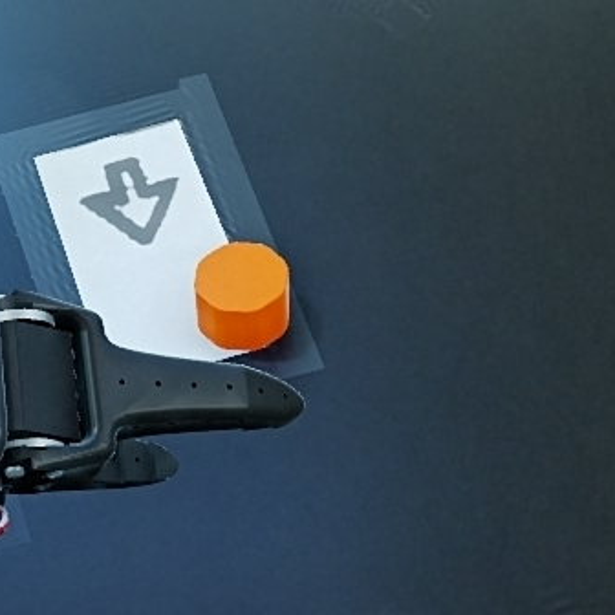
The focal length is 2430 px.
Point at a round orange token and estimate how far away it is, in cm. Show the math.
Pixel: (258, 295)
Edge pixels: (241, 243), (241, 350)
Apparent size = 350 - 243 = 107 px
Physical size ≈ 3.5 cm
Distance from the camera = focal length · physical size / apparent size = 2430 · 3.5 / 107 = 79.5 cm
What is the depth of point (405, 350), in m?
0.79
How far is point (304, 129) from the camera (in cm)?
85.7
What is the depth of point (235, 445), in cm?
77.8
